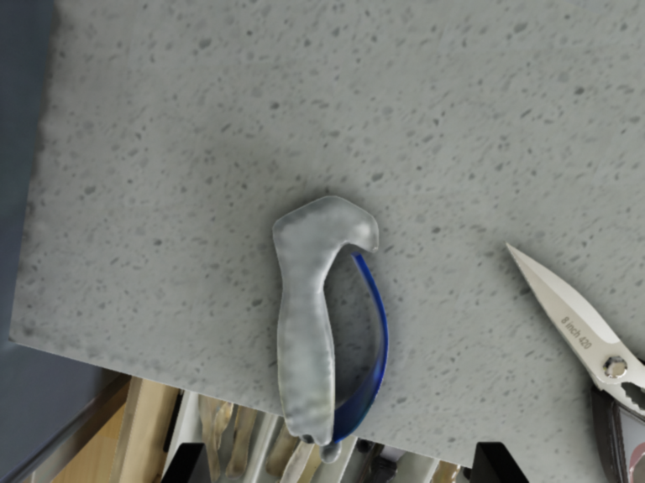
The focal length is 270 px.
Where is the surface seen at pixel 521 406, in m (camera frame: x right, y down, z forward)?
(0.120, 0.099, 0.160)

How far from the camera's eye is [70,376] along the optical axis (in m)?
0.211

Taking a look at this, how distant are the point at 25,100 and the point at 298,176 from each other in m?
0.132

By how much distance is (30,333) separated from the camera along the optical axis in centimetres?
15.2

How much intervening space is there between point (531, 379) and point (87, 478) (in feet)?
6.366

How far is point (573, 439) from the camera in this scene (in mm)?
164

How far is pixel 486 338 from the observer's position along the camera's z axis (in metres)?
0.153

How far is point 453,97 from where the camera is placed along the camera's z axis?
5.15 inches

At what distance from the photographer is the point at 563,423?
0.533ft

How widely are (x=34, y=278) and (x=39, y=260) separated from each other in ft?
0.037

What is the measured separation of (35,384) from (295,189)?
224mm

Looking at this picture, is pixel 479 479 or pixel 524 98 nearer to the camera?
pixel 479 479

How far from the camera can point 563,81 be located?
0.425ft

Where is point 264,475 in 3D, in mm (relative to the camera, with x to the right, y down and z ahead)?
(-77, 311, 354)

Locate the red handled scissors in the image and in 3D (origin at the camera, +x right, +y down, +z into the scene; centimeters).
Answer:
(595,334), at (14.5, 5.0, 14.2)

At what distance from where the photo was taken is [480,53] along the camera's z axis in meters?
0.127

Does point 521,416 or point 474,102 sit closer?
point 474,102

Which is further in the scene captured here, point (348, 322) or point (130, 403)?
point (130, 403)
